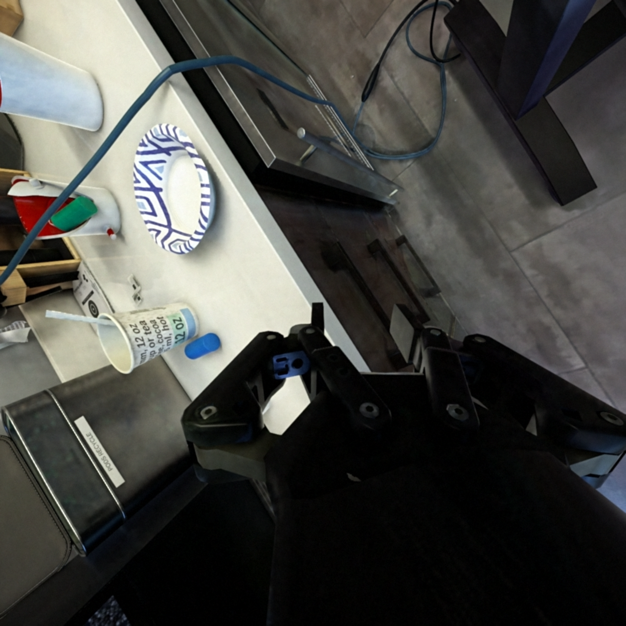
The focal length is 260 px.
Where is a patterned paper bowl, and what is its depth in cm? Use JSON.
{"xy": [187, 204], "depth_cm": 36.0}
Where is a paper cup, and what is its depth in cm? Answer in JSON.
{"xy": [142, 340], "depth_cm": 34.3}
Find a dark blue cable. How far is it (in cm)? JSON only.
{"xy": [52, 209], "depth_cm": 36.4}
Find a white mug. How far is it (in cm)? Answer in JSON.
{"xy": [34, 76], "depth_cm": 32.9}
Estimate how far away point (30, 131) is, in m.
0.539
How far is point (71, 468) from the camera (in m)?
0.361
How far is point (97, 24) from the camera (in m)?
0.355
